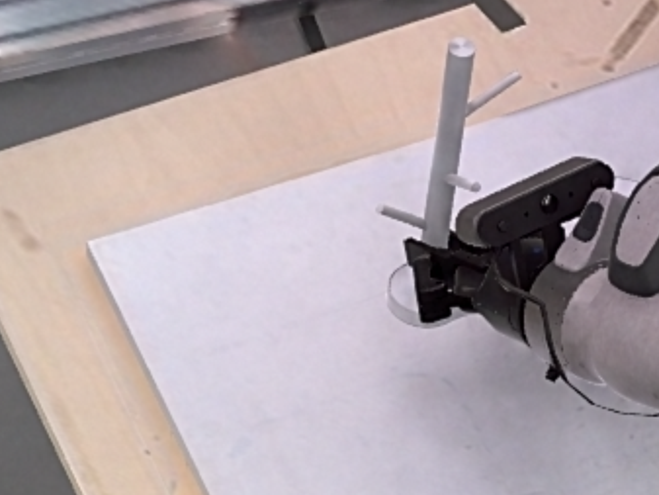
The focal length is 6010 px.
The image puts the peg stand at (458, 75) at a depth of 14.1 feet.
Measured from the camera, the point at (622, 212) is 13.8 feet away.
The z-distance from the camera to the point at (595, 241) is 13.9 feet.
From the lens, the point at (507, 360) is about 14.9 feet away.
In the real scene, the peg stand at (458, 75) and the point at (595, 241) are separated by 0.5 feet, point to point.
In this image, the depth of the point at (302, 380) is roughly 14.8 feet.
The distance from the camera to the point at (351, 208) is 15.1 feet.
The distance between the lens and the point at (413, 494) is 14.7 feet.
